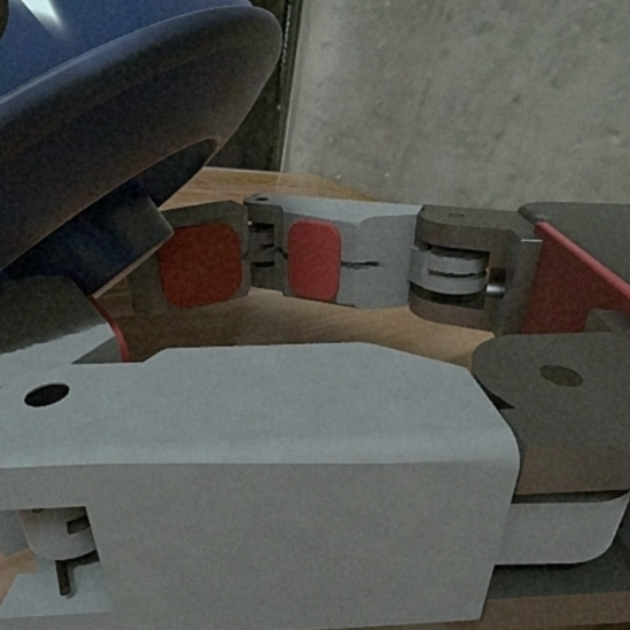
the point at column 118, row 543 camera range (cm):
6.0
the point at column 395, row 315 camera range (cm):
28.9
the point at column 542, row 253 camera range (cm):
13.5
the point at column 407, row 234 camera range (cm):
16.5
